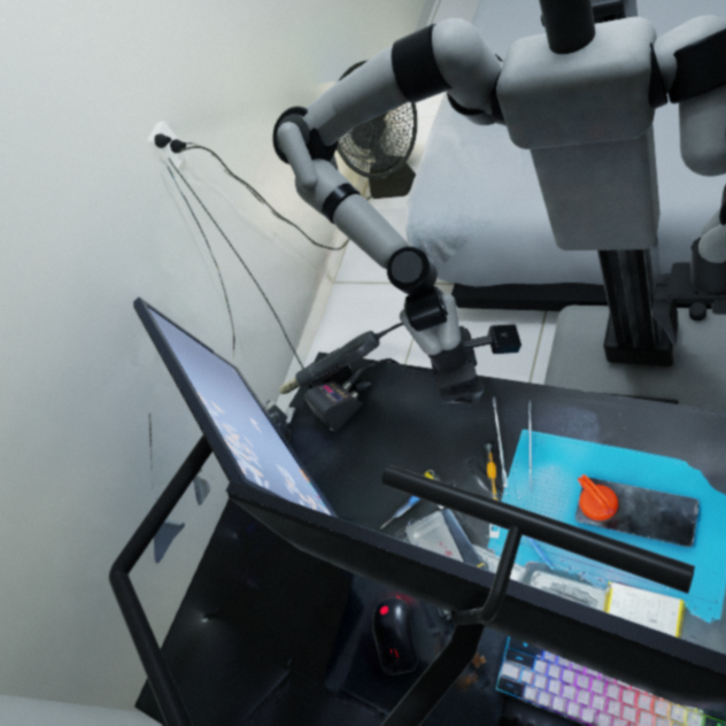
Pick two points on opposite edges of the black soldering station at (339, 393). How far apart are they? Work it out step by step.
True size ≈ 10.2 cm
Endpoints: (320, 375), (356, 410)
Size in pixels = √((356 - 320)² + (410 - 375)²) = 50 px
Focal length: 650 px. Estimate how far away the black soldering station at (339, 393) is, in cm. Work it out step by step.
Distance from the camera = focal length × true size / size in pixels = 650 × 10.2 / 50 = 132.6 cm
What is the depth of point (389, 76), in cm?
90.5
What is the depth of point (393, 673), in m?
1.021
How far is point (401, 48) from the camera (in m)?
0.886
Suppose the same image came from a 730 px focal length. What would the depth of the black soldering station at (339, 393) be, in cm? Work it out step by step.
Distance from the camera = focal length × true size / size in pixels = 730 × 10.2 / 50 = 148.9 cm
